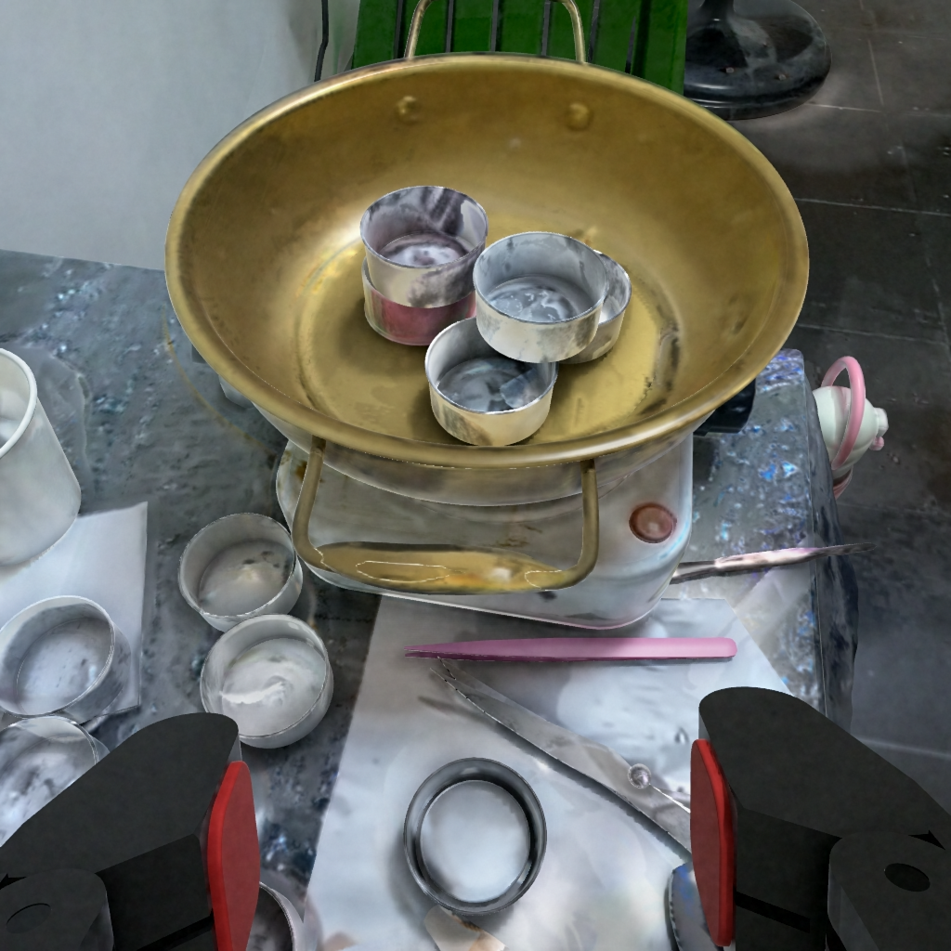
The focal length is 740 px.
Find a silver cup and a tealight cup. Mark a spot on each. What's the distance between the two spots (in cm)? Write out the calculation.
Silver cup: at (563, 285), depth ≈ 24.9 cm
Tealight cup: at (257, 657), depth ≈ 26.5 cm
Gap across the image ≈ 16.8 cm
Depth gap = 26.5 - 24.9 = 1.6 cm
Straight-line distance = √(gap across the image² + depth gap²) = √(16.8² + 1.6²) = 16.9 cm
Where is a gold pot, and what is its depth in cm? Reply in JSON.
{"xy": [291, 229], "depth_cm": 28.2}
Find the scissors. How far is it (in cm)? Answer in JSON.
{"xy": [506, 710], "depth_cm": 24.9}
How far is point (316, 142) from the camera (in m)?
0.278
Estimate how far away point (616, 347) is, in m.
0.263
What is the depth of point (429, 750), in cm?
24.8
